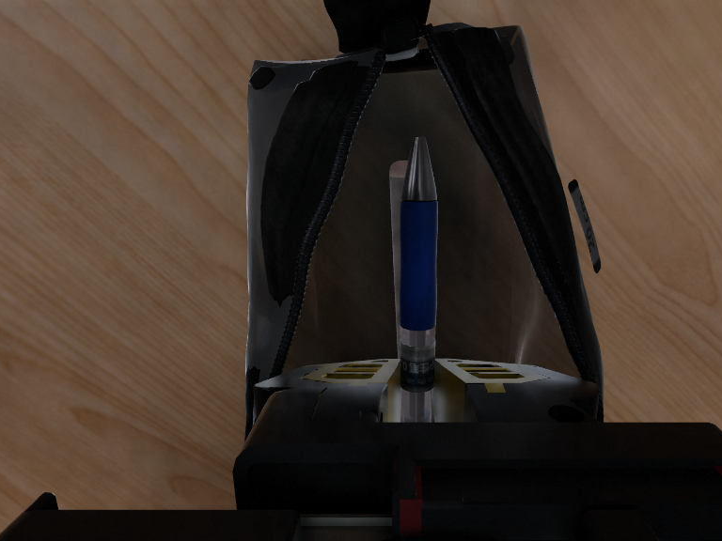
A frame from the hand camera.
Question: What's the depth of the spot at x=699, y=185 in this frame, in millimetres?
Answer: I'd estimate 160 mm.

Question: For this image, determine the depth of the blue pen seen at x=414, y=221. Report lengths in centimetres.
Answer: I'd estimate 12.7 cm.

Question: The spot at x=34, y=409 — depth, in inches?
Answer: 8.2 in or so.

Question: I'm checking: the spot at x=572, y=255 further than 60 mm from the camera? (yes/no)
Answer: Yes

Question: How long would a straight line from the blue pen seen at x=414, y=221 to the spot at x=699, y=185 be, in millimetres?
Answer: The distance is about 117 mm.

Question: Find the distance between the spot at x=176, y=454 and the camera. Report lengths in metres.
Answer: 0.210 m, roughly.

